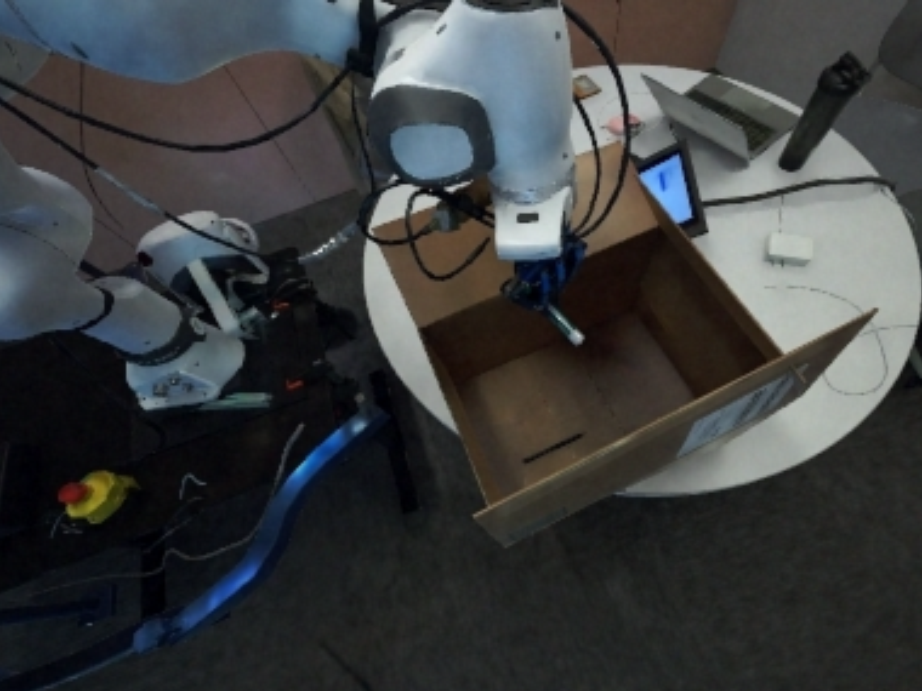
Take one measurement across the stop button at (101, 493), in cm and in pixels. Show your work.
Physical size ≈ 9.5 cm
Edge pixels: (97, 473), (107, 521)
Size in the image = sqrt((107 - 97)^2 + (521 - 473)^2) = 49 px
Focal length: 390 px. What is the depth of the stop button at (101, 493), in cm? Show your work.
Depth = focal length * physical size / size in the image = 390 * 9.5 / 49 = 75.6 cm
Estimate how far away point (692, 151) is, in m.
1.094
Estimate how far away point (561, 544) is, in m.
1.395
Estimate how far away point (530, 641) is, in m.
1.288
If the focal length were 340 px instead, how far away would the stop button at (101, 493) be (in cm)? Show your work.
Depth = focal length * physical size / size in the image = 340 * 9.5 / 49 = 65.9 cm
